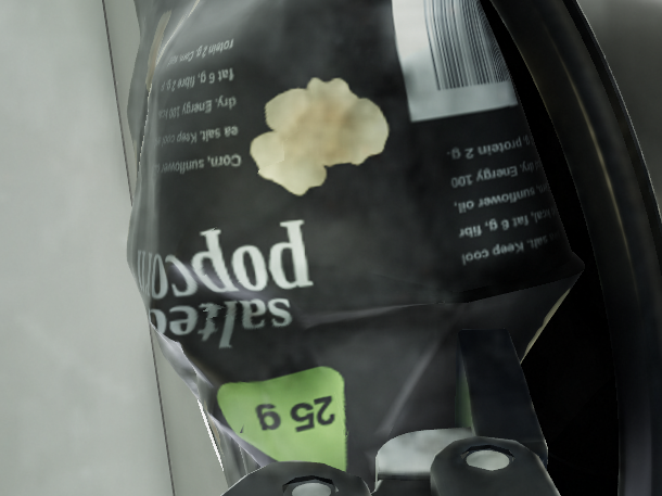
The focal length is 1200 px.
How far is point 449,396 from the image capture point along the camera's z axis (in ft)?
0.623

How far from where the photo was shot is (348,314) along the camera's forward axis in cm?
18.1

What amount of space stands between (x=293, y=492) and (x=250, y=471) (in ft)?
0.335

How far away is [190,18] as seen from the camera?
0.679 feet

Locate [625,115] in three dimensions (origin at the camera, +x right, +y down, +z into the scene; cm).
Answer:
(3.7, -1.6, 14.9)

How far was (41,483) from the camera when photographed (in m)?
0.462

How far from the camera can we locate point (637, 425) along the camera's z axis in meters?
0.155

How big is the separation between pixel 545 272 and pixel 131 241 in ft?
0.244

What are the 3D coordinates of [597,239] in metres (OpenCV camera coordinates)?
(0.034, -0.001, 0.154)

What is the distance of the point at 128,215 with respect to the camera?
1.540ft

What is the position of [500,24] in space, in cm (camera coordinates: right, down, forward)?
(3.5, -4.6, 24.9)

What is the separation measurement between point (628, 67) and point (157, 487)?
1.166ft

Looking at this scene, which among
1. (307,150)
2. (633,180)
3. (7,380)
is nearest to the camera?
(633,180)

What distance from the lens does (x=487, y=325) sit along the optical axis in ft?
0.603

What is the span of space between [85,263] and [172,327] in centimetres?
27.9

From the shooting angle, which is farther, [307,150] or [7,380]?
[7,380]

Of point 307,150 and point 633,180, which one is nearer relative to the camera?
point 633,180

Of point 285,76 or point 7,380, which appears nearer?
point 285,76

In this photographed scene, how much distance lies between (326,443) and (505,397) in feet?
0.172

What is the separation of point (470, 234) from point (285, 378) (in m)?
0.036

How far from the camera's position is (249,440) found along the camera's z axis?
18.7 cm

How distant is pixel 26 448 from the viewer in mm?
457

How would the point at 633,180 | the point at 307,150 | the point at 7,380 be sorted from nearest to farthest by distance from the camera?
the point at 633,180
the point at 307,150
the point at 7,380
